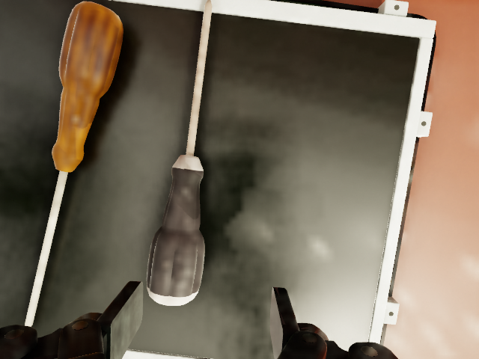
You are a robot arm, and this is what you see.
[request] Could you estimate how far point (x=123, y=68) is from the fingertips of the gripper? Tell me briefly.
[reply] It measures 15.2cm.
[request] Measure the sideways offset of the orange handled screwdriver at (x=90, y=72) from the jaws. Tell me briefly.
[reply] 6.9cm left, approximately.
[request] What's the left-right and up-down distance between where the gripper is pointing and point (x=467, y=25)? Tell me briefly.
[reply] Approximately 18.8cm right and 16.7cm up.
